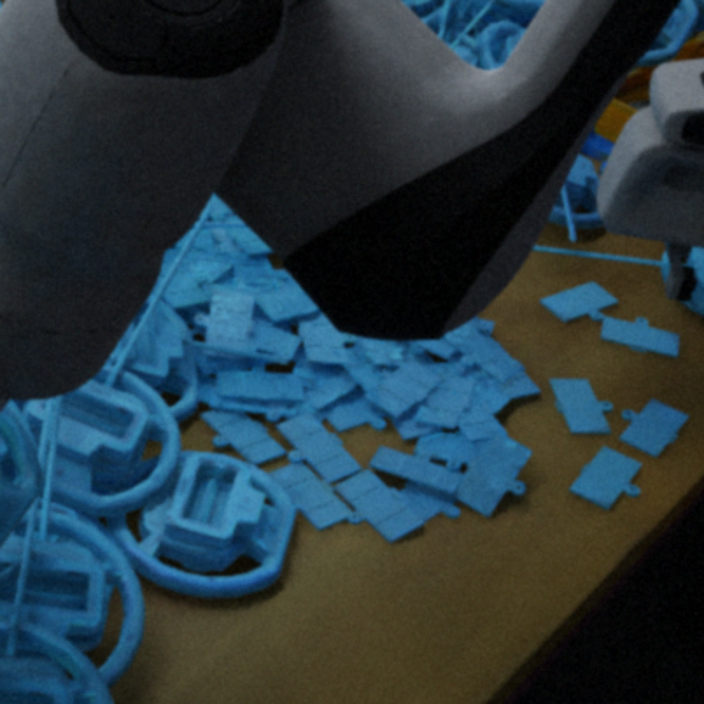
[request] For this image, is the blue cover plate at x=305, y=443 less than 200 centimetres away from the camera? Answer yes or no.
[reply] Yes.
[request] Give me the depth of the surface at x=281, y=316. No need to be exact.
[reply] 106 centimetres.
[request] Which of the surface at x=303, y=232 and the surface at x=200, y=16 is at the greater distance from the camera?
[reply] The surface at x=303, y=232.
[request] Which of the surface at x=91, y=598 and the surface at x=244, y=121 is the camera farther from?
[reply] The surface at x=91, y=598.
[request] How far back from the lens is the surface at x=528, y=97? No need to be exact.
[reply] 57 centimetres.
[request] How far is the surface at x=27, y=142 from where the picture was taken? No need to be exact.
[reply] 51 centimetres.
